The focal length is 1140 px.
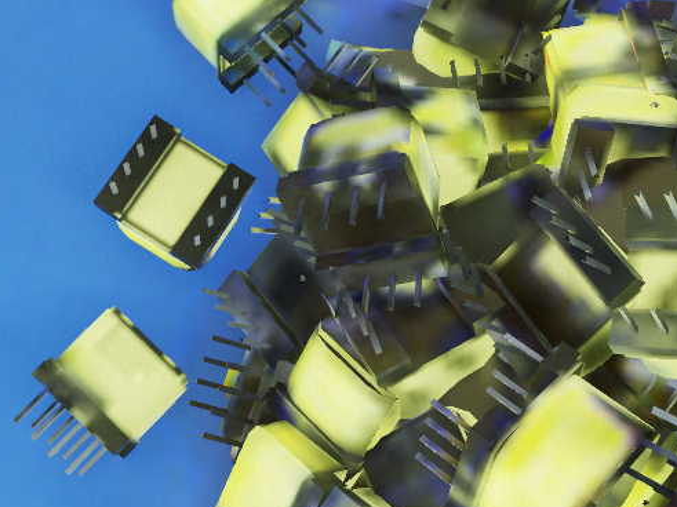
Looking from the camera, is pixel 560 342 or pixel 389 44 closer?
pixel 560 342

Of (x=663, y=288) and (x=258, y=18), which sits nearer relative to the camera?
(x=663, y=288)

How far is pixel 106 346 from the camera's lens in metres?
0.170

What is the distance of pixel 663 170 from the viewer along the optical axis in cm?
15.2

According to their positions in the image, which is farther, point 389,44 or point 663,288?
point 389,44

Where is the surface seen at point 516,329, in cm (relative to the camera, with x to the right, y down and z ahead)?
(2.3, 1.0, 14.6)

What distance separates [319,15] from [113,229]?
5.3cm

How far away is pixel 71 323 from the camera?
0.188m

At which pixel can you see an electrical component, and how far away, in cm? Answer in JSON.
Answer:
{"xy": [393, 192], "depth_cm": 14.2}

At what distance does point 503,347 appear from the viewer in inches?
5.55

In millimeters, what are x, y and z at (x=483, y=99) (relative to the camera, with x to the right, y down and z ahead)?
(22, -23, 172)

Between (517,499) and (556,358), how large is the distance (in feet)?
0.059

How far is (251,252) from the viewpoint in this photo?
19.3 centimetres

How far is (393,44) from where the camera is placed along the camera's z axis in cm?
20.3

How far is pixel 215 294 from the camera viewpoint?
0.167m

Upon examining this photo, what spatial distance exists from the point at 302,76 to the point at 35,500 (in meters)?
0.080

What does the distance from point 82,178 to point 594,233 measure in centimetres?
9.2

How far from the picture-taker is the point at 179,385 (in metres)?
0.173
